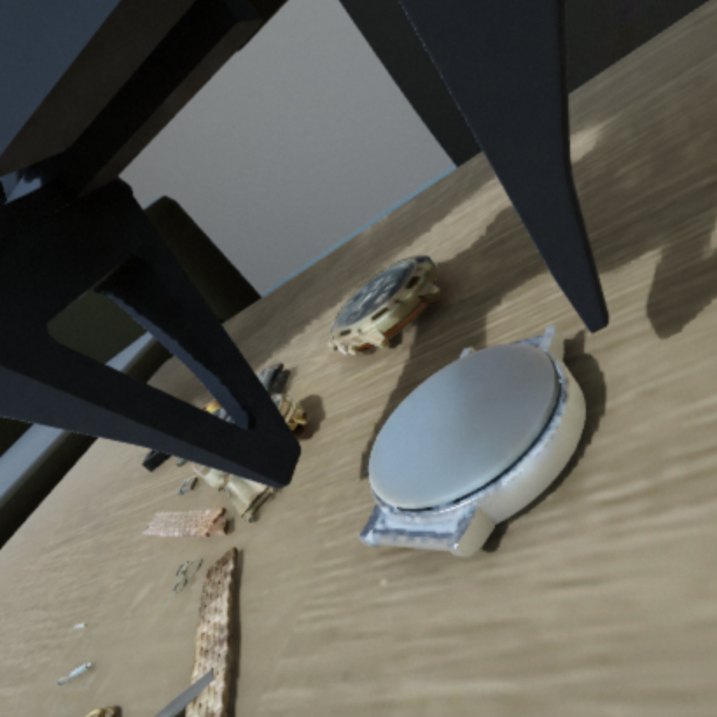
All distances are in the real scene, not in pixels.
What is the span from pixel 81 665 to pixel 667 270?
0.642 feet

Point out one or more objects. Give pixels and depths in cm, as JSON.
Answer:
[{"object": "silver round watch case", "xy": [434, 452], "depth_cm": 10.9}]

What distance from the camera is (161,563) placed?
0.18 meters

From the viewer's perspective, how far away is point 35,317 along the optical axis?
0.330 ft

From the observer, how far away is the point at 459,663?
82 millimetres

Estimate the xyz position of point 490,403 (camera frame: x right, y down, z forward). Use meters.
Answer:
(0.026, 0.010, 0.109)

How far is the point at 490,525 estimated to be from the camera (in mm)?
95

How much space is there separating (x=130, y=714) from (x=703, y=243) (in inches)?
6.77

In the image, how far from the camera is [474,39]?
6.1 cm

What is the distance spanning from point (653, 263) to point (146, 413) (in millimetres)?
117

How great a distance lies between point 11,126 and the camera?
6.6 centimetres

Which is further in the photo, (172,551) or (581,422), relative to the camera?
(172,551)

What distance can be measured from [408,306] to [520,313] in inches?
1.90

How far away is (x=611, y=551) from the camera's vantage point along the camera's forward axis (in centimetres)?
8.0

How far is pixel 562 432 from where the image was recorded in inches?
3.81

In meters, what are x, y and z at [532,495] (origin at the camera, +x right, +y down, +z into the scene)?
(0.030, 0.025, 0.095)
